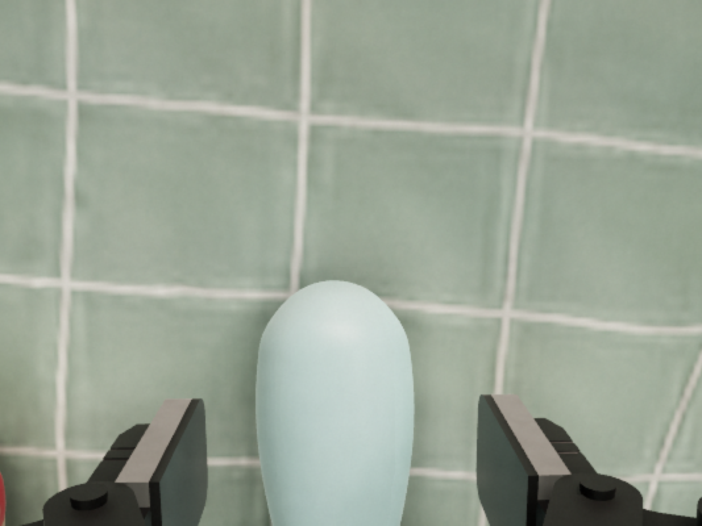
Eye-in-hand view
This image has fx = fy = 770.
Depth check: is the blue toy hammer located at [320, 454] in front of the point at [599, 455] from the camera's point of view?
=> Yes.
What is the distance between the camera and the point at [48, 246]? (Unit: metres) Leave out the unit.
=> 0.161
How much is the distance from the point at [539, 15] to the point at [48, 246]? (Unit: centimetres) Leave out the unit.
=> 11.2
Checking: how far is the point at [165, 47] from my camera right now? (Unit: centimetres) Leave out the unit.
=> 15.5
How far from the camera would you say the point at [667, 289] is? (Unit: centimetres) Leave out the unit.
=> 16.8
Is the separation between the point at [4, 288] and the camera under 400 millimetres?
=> Yes.
